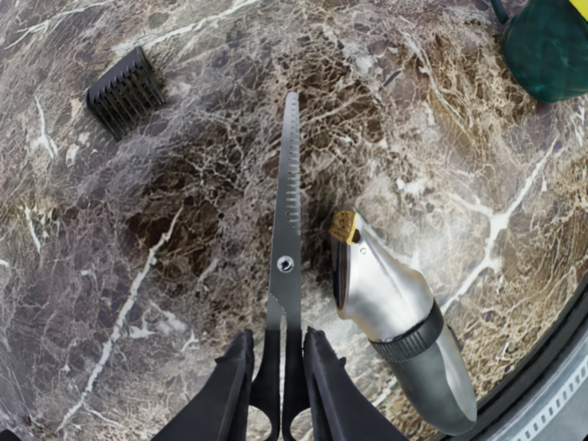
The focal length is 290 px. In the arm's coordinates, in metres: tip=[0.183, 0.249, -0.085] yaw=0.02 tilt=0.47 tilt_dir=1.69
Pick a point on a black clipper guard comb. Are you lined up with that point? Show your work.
Black clipper guard comb: at (125, 66)
Going straight down, the gripper lands at: (279, 338)
Gap right in the picture ~ -0.103 m
Gap up in the picture ~ 0.138 m
Picture right, in the arm's axes = (cos(yaw), sin(yaw)) = (cos(0.02), sin(0.02)) = (1.000, 0.020)
Picture up, in the arm's axes = (-sin(yaw), cos(yaw)) = (-0.020, 1.000)
Move = gap right * picture right + gap up * picture up = -0.103 * (1.000, 0.020) + 0.138 * (-0.020, 1.000) = (-0.106, 0.136) m
Target = tip + move = (0.183, 0.249) + (-0.106, 0.136) = (0.077, 0.385) m
Length of the move = sqrt((-0.106)**2 + 0.136**2) = 0.172 m
Lined up (within 0.02 m)? 0.172 >= 0.02, so no
